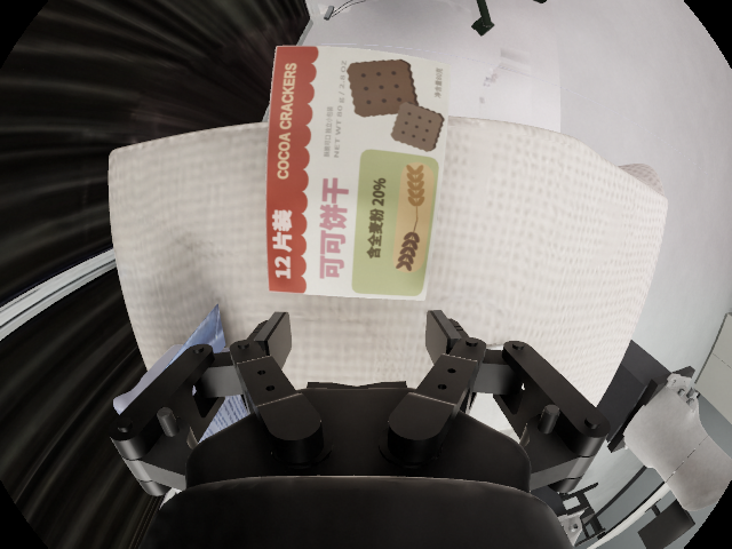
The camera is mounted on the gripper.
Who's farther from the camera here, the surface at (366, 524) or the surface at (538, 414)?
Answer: The surface at (538, 414)
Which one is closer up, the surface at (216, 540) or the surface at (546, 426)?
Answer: The surface at (216, 540)
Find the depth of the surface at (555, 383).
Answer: 2.9 inches
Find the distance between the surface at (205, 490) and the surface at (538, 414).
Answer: 3.5 inches
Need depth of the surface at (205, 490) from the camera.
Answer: 0.9 inches
